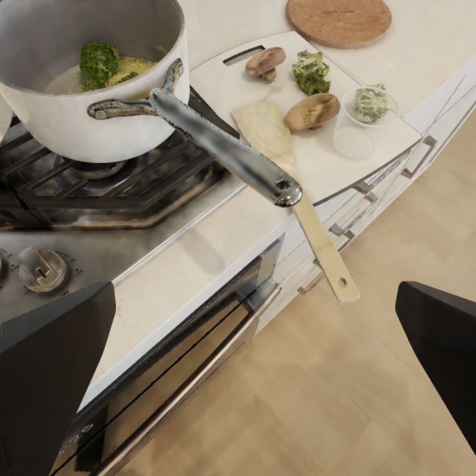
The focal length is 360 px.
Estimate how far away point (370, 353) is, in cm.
127.1
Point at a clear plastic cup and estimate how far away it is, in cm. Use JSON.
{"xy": [359, 135], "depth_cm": 42.3}
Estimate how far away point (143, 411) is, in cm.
63.8
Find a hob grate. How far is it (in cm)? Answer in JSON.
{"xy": [163, 187], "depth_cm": 39.7}
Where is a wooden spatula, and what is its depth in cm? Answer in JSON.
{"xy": [270, 121], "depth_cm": 48.8}
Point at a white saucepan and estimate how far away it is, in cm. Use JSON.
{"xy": [126, 115], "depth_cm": 32.3}
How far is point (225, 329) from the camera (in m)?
0.670
